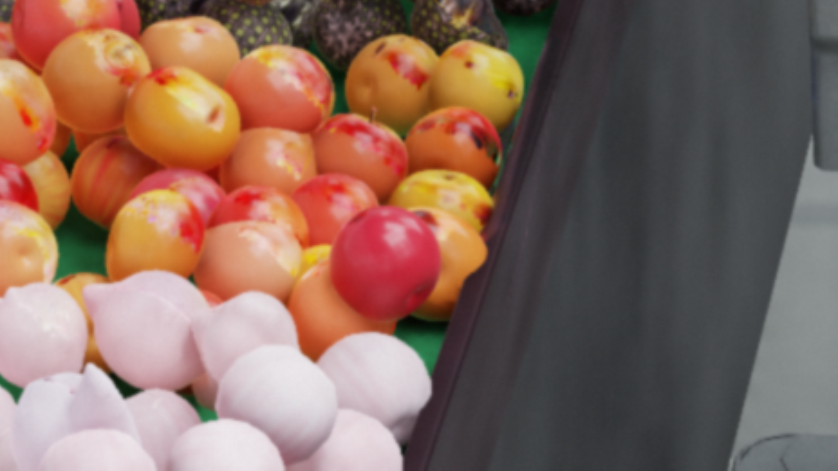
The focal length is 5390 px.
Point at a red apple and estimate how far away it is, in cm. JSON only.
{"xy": [371, 278], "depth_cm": 370.7}
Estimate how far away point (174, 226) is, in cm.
374.8
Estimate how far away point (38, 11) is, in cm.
395.5
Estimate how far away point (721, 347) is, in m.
5.071
